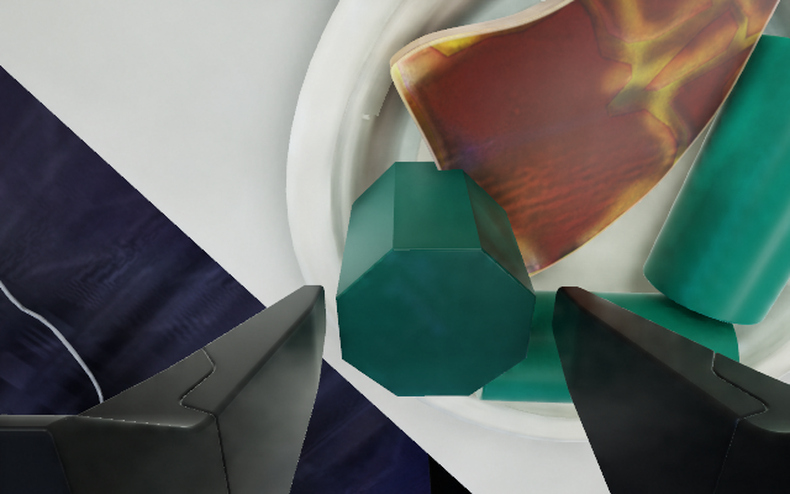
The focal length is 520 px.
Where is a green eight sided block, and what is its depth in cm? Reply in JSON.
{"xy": [437, 259], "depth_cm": 9.3}
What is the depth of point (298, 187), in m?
0.12
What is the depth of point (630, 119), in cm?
11.6
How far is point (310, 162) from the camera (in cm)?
12.1
